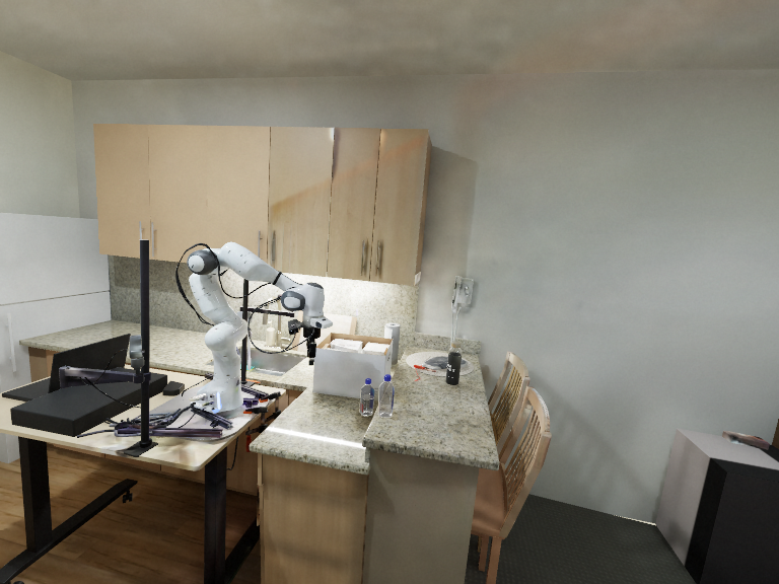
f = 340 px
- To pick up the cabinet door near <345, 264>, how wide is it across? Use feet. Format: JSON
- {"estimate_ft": 0.9}
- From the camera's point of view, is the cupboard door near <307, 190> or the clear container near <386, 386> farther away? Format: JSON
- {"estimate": "cupboard door"}
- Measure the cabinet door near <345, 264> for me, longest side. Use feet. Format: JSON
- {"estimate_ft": 3.0}
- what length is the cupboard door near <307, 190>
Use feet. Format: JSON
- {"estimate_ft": 3.0}
